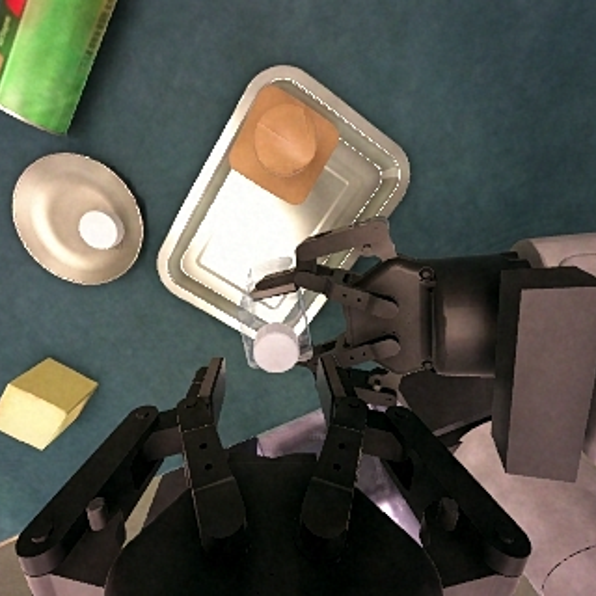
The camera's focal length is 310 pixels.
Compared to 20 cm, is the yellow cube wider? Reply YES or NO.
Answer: NO
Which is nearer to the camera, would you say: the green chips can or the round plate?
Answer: Of the green chips can and the round plate, the shallower in depth is the green chips can.
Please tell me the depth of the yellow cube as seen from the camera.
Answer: Along the camera's viewing axis, the yellow cube is 36.0 cm out.
